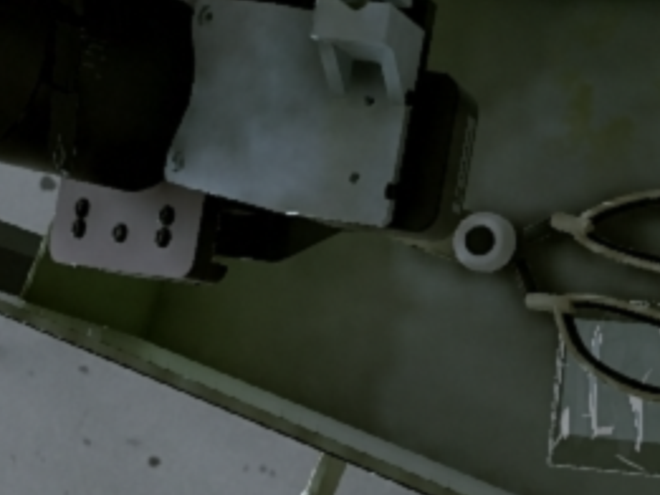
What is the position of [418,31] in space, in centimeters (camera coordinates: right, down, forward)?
(2.2, -5.4, 46.2)

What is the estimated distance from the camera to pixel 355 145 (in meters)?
0.464

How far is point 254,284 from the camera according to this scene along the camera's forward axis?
761 millimetres

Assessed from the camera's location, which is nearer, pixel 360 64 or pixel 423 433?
pixel 360 64

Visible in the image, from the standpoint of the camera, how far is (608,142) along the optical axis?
717 mm

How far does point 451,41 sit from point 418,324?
117mm

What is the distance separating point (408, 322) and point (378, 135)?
0.278m

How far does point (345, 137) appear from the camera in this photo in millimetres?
465

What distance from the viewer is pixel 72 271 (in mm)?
712

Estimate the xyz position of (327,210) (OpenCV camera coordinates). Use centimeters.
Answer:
(-0.1, -0.9, 46.5)

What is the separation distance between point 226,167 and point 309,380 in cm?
27.7

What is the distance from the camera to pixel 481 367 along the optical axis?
2.360 feet

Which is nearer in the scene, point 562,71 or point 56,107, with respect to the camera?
point 56,107

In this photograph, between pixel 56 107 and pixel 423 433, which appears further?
pixel 423 433

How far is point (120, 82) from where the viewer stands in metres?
0.478

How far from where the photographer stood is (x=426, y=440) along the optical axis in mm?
722

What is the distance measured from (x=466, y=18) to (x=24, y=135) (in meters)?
0.315
